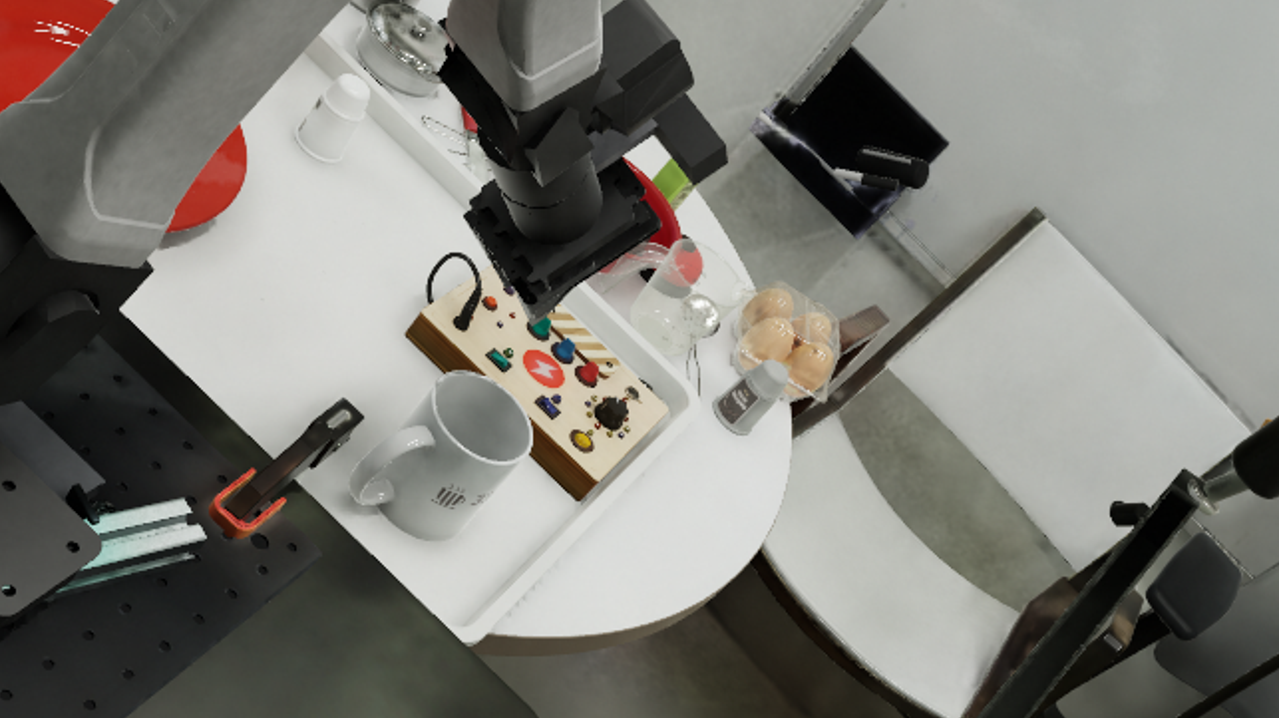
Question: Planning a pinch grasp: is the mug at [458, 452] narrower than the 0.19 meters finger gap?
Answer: Yes

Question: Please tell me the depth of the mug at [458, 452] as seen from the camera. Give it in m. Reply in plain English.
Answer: Looks like 1.01 meters.

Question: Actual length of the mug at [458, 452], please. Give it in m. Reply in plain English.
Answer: Somewhere around 0.12 meters.

